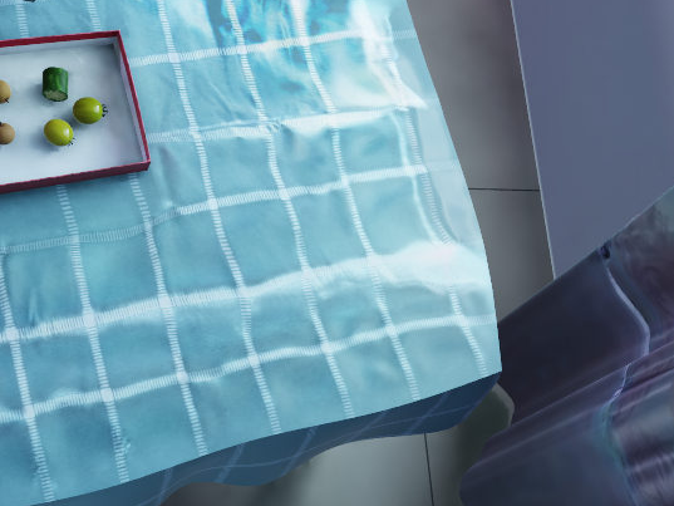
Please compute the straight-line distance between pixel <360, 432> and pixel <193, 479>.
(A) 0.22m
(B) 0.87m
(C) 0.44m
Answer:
(A)
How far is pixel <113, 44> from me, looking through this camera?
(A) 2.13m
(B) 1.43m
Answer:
(B)
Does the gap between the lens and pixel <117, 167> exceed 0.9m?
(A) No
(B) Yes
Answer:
(B)
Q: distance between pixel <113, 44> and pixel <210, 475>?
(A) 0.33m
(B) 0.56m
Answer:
(B)
